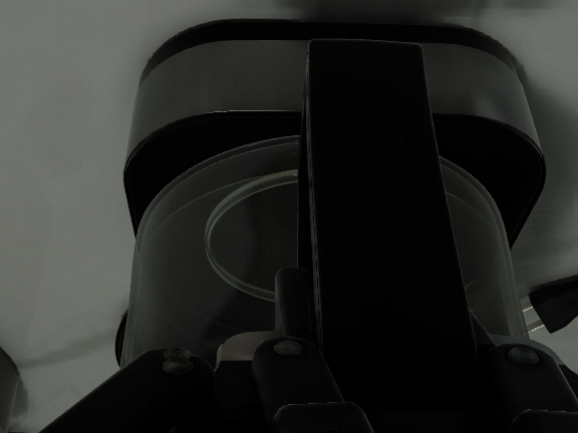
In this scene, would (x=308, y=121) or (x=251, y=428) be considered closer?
(x=251, y=428)

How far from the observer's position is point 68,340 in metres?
0.433

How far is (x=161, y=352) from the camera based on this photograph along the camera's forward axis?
0.383 ft

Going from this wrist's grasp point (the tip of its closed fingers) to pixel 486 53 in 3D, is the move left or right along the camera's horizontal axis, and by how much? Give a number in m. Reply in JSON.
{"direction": "right", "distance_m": 0.050}

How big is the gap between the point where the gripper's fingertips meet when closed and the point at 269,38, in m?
0.109

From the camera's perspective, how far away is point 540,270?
37.7 cm

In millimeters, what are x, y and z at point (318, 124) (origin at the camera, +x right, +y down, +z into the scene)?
(6, -19, 149)

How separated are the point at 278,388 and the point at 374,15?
16.9cm

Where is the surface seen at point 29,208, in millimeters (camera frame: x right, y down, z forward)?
(-119, -3, 327)

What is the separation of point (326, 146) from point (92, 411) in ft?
0.231

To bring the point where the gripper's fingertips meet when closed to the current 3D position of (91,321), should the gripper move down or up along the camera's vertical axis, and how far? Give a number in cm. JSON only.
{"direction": "down", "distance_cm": 4.0}

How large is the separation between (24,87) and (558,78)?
198 mm

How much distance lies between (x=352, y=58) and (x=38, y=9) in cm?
13.0

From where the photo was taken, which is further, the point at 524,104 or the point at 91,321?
the point at 91,321

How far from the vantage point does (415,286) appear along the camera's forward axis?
5.02 inches

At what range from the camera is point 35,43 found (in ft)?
0.821

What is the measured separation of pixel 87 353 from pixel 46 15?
0.261 meters

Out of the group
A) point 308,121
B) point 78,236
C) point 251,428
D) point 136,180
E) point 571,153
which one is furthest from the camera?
point 78,236

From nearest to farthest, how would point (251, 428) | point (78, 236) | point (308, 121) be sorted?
point (251, 428)
point (308, 121)
point (78, 236)

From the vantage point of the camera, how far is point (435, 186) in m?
0.142

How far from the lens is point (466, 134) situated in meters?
0.227

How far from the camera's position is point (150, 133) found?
225mm

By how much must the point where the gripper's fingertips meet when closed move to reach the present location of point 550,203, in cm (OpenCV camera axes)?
(10.2, -2.6, 16.5)

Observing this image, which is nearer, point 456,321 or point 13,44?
point 456,321

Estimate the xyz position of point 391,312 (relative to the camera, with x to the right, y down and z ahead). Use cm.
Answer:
(1.7, 1.6, 12.4)

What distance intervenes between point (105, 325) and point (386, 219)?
316 mm

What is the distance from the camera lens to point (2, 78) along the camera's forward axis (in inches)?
10.35
